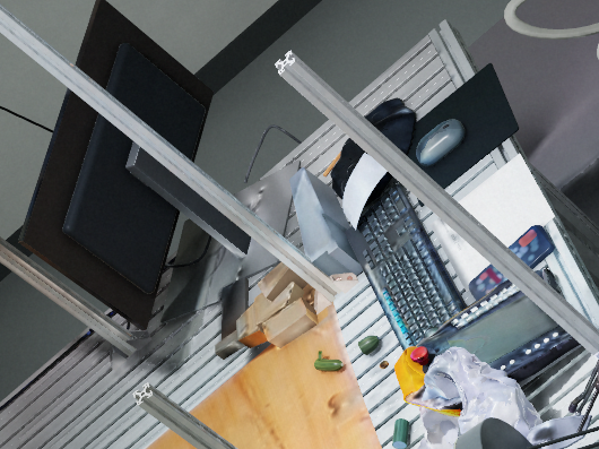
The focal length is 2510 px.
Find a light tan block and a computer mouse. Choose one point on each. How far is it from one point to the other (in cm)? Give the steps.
Light tan block: pixel (262, 303), depth ≈ 456.3 cm
Computer mouse: pixel (441, 132), depth ≈ 451.9 cm
Difference across the image ≈ 44.7 cm
Depth difference = 456.3 - 451.9 = 4.4 cm
Straight-line distance = √(difference across the image² + depth difference²) = √(44.7² + 4.4²) = 44.9 cm
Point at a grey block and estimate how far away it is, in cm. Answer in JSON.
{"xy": [312, 195], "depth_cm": 458.3}
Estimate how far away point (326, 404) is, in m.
4.35
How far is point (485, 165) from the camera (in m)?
4.44
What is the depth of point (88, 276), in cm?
448.0
